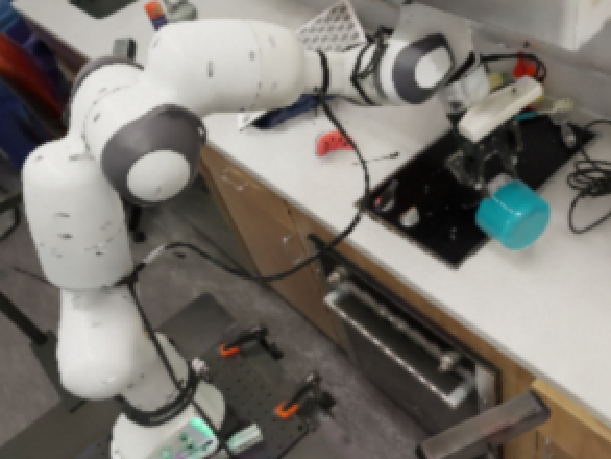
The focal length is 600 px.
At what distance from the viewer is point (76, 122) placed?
733 millimetres

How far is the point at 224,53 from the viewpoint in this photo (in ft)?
2.243

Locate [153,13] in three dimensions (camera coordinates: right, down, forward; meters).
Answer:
(-0.483, -0.693, 1.984)

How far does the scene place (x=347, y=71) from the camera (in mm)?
914

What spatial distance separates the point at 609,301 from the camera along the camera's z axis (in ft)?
3.268

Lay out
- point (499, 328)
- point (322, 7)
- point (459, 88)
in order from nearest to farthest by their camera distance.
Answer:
point (459, 88) → point (499, 328) → point (322, 7)

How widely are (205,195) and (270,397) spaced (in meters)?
1.009

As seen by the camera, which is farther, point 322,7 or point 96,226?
point 322,7

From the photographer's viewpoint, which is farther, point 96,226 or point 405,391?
point 405,391

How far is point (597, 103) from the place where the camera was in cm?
129.9

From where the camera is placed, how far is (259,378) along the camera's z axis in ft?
4.003

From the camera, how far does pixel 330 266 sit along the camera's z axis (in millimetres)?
1459

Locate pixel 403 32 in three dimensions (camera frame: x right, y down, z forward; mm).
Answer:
(141, -281, 847)

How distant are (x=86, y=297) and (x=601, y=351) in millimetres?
806

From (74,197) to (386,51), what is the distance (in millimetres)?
459

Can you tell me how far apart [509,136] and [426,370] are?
0.621 m

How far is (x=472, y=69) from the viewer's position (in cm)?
88.8
